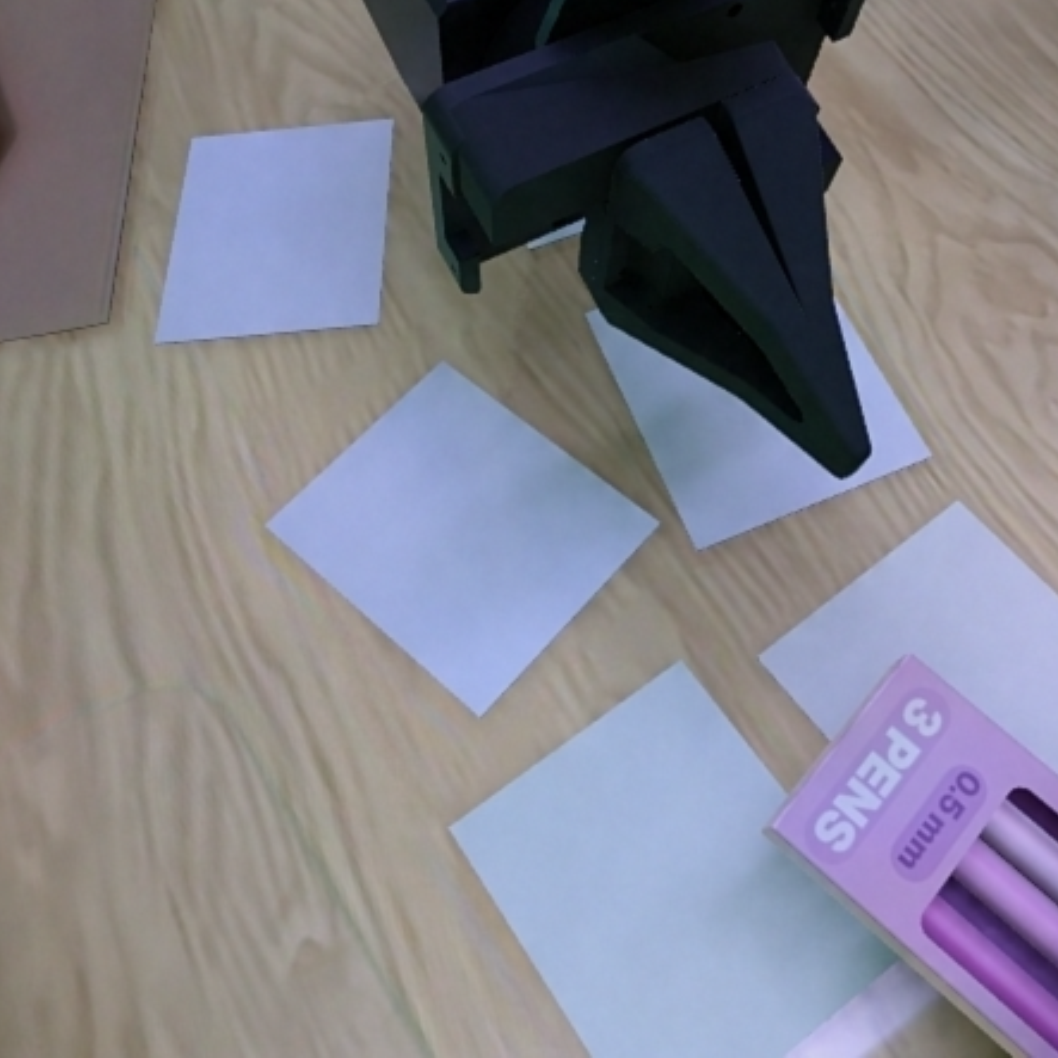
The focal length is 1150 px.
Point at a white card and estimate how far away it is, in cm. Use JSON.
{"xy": [481, 483], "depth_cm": 41.1}
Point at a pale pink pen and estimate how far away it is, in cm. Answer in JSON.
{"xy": [1013, 839], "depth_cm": 27.9}
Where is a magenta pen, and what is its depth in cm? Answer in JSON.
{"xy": [985, 961], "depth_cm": 26.9}
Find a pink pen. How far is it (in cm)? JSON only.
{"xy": [1006, 899], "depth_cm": 27.4}
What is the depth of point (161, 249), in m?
0.477
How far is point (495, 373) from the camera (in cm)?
43.5
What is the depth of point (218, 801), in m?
0.366
